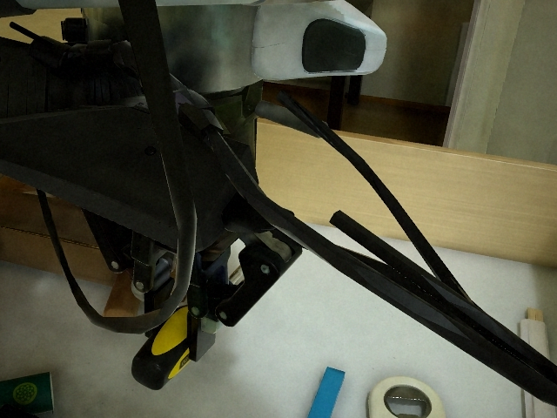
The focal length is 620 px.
Query: Which of these two is further from the camera: the surface at (203, 298), the small blue strip at (324, 402)? Return JSON.
Result: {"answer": "small blue strip at (324, 402)"}
Query: distance camera the surface at (179, 17)
In centimetres, please. Return JSON.
Result: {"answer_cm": 23.4}
Query: camera to the surface at (435, 302) distance pls
In centimetres, please. Return JSON.
Result: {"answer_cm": 18.6}
Query: Quick one: depth of the surface at (332, 184), in centimetres? Return JSON.
Result: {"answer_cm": 57.8}
Query: Say whether the surface at (325, 314) is located less than 70 cm from the camera that shot this. Return JSON.
Result: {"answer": true}
Query: How far back is the surface at (271, 130) relative to the surface at (314, 368), as seen by the camera, in centimetres? Return JSON.
Result: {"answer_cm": 12.4}
